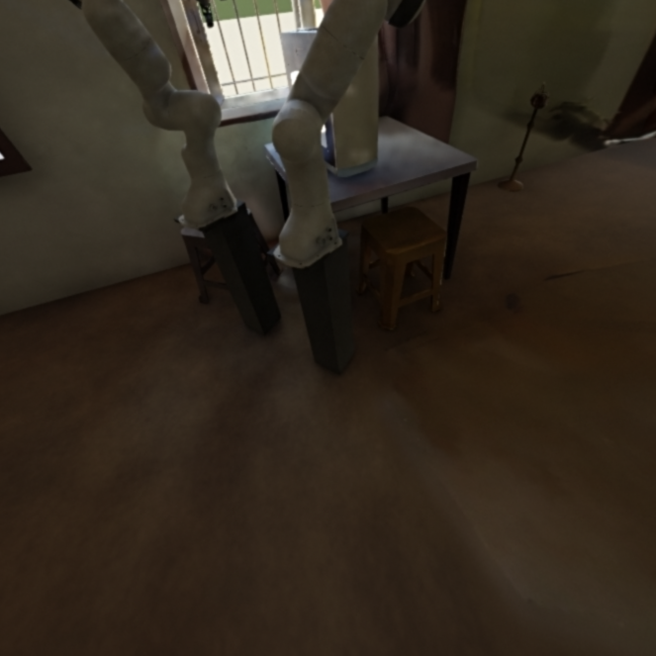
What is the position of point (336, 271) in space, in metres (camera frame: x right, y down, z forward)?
(0.031, -0.212, 1.003)

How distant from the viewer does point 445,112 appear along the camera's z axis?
1.723 meters

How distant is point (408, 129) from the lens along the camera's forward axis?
144.7 cm

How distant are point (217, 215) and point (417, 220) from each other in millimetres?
874

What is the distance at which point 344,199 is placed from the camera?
1075 mm

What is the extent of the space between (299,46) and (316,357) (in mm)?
1243

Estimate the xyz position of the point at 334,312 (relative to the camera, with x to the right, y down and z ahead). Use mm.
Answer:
(27, -85, 1121)

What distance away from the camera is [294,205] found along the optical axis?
0.813 m

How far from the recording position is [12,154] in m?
1.327

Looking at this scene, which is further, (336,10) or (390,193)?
(390,193)

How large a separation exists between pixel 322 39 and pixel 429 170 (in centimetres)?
77.8

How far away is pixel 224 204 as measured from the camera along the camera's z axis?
1045 mm

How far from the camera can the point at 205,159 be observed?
928 mm

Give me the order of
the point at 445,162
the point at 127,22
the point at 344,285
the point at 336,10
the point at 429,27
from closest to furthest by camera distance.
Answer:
the point at 336,10 → the point at 127,22 → the point at 344,285 → the point at 445,162 → the point at 429,27

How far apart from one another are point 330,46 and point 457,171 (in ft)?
2.822

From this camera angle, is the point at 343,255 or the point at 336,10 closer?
the point at 336,10

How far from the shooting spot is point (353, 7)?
0.459 m
